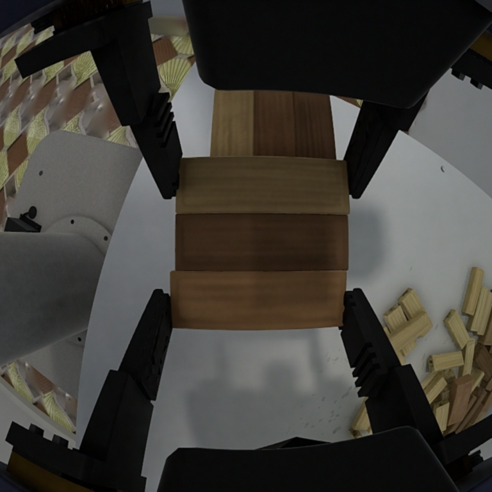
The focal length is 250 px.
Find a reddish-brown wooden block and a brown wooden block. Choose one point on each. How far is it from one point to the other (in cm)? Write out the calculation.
Reddish-brown wooden block: at (301, 306), depth ≈ 8.9 cm
Brown wooden block: at (325, 252), depth ≈ 9.2 cm
Gap across the image ≈ 2.2 cm
Depth gap = 9.2 - 8.9 = 0.3 cm
Distance = √(gap across the image² + depth gap²) = √(2.2² + 0.3²) = 2.2 cm
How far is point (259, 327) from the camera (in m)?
0.09
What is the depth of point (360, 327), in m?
0.07
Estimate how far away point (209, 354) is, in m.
0.20
